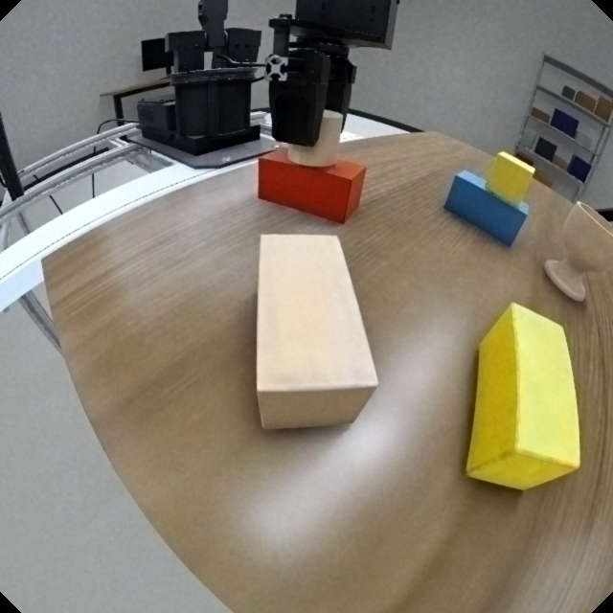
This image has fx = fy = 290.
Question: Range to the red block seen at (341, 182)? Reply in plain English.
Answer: About 5.8 inches.

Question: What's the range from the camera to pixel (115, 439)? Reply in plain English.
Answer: About 2.9 inches from the camera.

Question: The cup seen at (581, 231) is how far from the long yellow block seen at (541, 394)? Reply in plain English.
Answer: Roughly 5.5 inches in a straight line.

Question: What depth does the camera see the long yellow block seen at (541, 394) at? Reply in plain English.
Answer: It's roughly 2.6 inches from the lens.

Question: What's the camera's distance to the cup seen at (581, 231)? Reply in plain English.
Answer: The depth is 4.7 inches.

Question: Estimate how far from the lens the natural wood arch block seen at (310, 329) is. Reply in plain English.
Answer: It's 3.0 inches away.

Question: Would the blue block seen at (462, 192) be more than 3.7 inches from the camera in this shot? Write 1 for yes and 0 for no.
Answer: 1

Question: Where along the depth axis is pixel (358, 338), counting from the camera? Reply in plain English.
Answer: About 2.9 inches.

